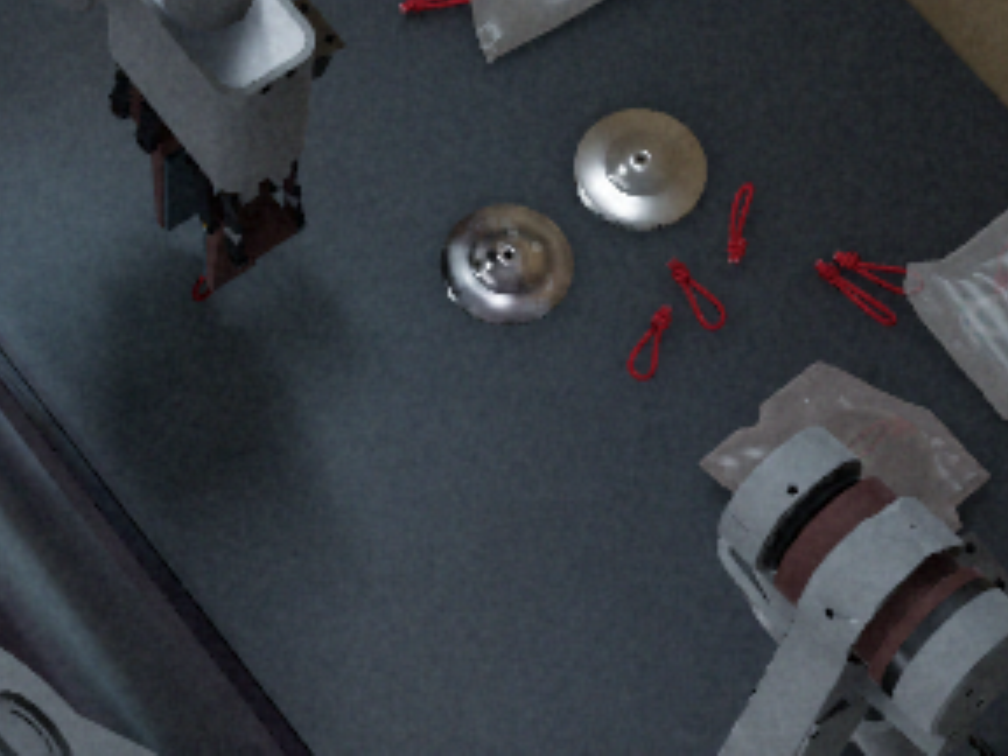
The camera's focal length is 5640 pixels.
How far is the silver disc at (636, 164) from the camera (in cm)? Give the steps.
Actual span: about 5.3 cm
Endpoints: (595, 123), (685, 213)
Span in pixels = sqrt((685 - 595)^2 + (213 - 123)^2) = 127 px
Distance from the camera = focal length * actual span / span in pixels = 5640 * 5.3 / 127 = 235.4 cm
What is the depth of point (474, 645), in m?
2.183
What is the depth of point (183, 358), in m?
2.240
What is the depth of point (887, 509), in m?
1.682
